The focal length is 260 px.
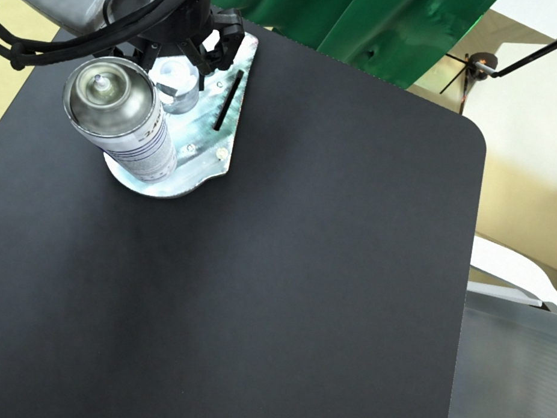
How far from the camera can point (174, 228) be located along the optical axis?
32.9cm

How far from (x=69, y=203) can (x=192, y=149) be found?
168 millimetres

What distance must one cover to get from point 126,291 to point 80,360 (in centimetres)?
8.4

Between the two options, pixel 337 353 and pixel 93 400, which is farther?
pixel 337 353

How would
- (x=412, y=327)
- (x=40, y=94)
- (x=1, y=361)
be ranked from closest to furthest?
(x=1, y=361)
(x=40, y=94)
(x=412, y=327)

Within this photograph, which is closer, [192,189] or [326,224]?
[192,189]

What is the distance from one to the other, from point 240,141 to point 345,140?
6.41 inches

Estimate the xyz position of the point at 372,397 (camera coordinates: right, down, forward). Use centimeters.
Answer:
(11.1, 23.4, 39.2)

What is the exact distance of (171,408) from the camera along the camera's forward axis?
31.7 cm

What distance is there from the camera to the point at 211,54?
0.256 meters

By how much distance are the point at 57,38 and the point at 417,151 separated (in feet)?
1.849

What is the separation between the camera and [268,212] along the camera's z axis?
0.369m

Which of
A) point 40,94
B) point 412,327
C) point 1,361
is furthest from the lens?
point 412,327

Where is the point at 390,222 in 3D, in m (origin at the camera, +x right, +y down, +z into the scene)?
(0.157, 0.015, 0.423)

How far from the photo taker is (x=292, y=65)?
0.399 metres

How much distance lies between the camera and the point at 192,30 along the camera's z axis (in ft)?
0.574

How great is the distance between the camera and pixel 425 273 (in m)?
0.433

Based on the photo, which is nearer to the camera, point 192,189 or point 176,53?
point 176,53

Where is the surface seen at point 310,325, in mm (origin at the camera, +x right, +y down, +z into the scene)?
(35, 147, 375)

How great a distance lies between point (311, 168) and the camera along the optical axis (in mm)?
393

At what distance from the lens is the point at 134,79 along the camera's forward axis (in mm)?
146

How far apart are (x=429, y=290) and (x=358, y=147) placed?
22.8 cm

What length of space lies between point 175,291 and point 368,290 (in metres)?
0.260
